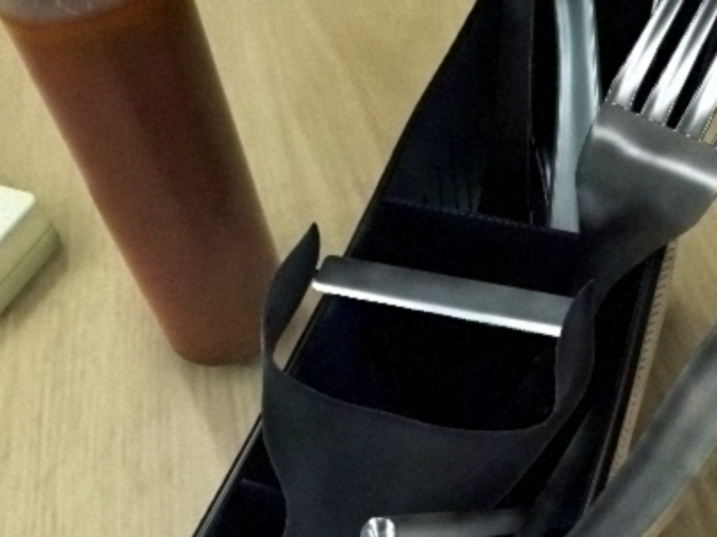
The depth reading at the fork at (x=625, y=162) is 0.176 meters.
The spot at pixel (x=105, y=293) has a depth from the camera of 0.361 meters.
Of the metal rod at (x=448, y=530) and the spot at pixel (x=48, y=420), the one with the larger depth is the spot at pixel (x=48, y=420).
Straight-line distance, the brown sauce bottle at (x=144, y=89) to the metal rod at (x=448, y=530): 0.169 meters.
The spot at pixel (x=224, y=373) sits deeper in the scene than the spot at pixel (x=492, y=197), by 0.062 meters.
